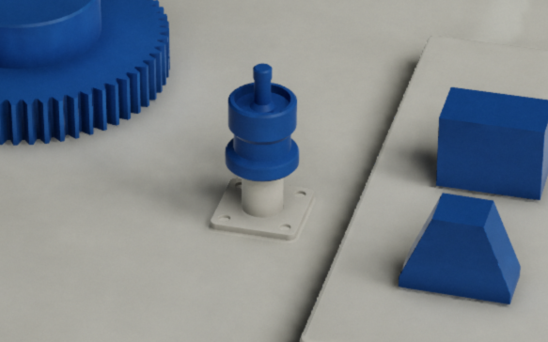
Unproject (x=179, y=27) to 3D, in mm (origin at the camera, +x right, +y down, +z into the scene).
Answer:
(-21, -32, 622)

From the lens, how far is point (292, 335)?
524 mm

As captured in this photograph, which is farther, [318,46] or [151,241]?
[318,46]

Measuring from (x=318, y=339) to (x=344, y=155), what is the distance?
0.08 m

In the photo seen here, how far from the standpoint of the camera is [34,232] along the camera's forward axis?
0.55m

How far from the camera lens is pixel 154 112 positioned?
592 mm

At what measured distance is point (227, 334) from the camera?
52.5 cm

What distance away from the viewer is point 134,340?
523 millimetres

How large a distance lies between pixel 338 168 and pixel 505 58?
48mm

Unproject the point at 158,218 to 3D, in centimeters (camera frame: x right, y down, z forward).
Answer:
(-2.3, 0.9, 55.7)

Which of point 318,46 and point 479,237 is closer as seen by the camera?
point 479,237

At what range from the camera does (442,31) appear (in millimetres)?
621

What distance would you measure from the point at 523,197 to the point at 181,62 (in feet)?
0.32

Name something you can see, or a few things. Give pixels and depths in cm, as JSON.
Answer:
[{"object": "blue stepped cylinder", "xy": [251, 158], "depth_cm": 54.6}, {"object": "small blue block", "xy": [450, 251], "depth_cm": 51.5}, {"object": "larger blue gear", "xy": [112, 67], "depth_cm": 58.7}]

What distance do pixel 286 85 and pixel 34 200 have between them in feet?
0.23

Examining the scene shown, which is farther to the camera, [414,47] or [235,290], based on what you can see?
[414,47]

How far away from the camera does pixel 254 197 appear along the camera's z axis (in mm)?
553

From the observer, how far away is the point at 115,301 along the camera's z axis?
0.53 metres
